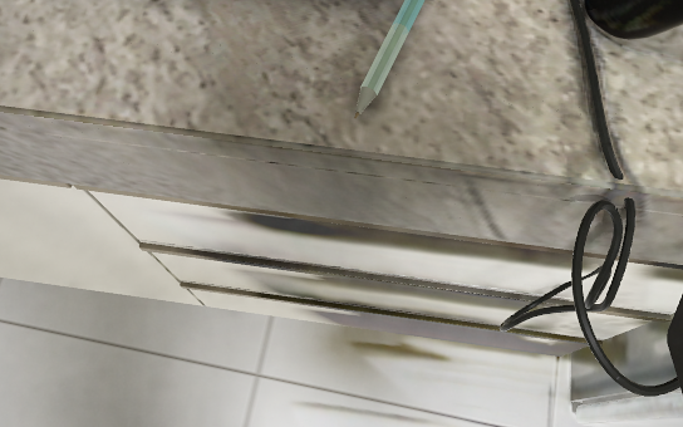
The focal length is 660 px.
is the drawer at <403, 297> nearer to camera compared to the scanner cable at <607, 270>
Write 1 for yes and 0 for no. 0
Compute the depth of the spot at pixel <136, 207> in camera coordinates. It's 44.8 cm away.
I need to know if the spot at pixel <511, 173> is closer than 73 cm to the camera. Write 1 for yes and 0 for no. 1
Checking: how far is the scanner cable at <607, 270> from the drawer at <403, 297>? Just about 29.2 cm.
